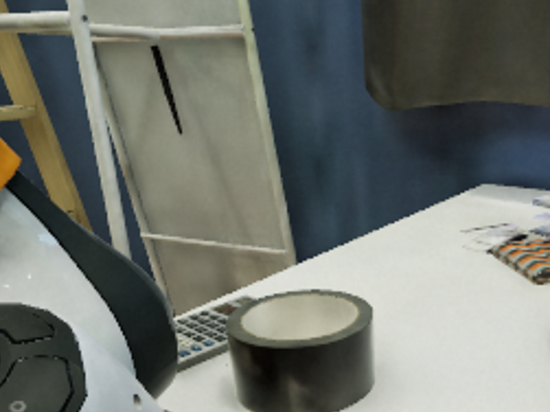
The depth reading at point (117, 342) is 292 mm.
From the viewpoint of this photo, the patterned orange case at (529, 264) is 578 mm away.
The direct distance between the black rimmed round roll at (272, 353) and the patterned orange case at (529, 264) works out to 326 mm.
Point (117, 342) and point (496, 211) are 669 mm apart.
